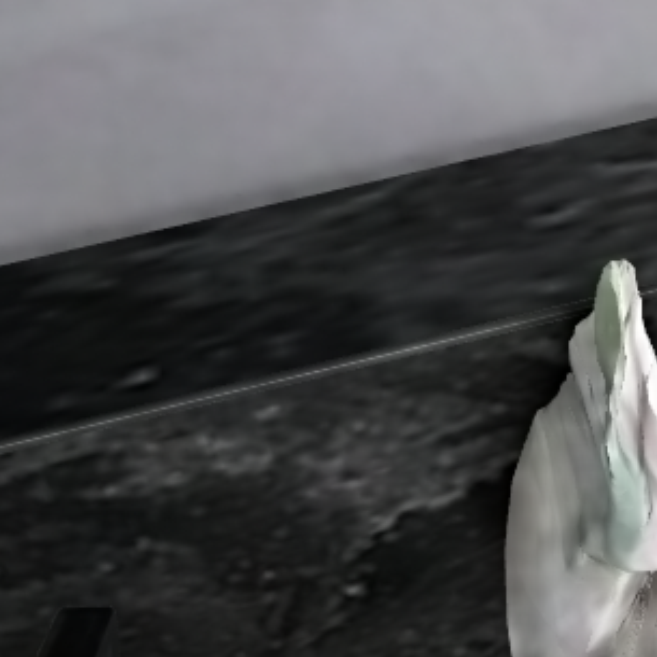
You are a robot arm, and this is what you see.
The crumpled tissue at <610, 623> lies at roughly 6.1 inches from the camera.
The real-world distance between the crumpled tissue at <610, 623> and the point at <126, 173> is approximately 5.3 inches.
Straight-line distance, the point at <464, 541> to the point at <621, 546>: 1.9 inches.
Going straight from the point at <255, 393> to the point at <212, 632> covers 2.0 inches.
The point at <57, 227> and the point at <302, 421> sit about 3.2 inches from each other.
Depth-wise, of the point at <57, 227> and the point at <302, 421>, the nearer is the point at <302, 421>.
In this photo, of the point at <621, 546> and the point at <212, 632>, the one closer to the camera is the point at <621, 546>.
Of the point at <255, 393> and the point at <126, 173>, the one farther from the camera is the point at <126, 173>.
